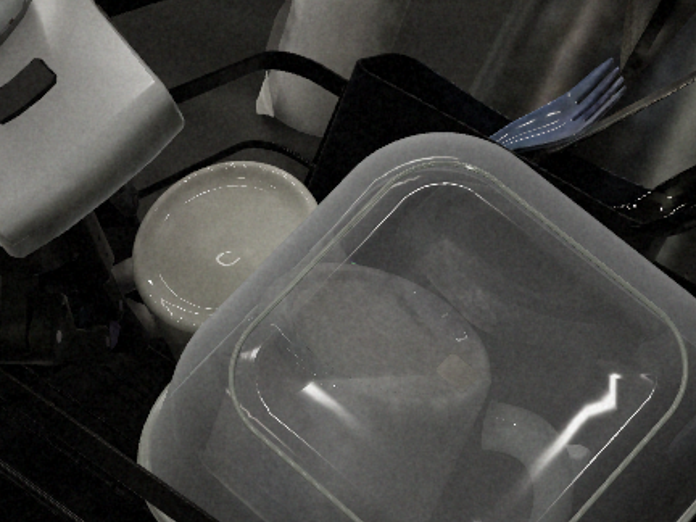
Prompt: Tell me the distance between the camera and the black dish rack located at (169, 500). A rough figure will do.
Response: 51 cm

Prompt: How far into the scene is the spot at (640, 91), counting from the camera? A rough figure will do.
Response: 80 cm

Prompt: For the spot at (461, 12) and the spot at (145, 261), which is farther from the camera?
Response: The spot at (461, 12)

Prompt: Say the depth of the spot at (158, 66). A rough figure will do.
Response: 101 cm

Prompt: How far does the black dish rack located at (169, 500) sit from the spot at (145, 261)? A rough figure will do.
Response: 13 cm

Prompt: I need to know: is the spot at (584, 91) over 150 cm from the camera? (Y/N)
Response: N

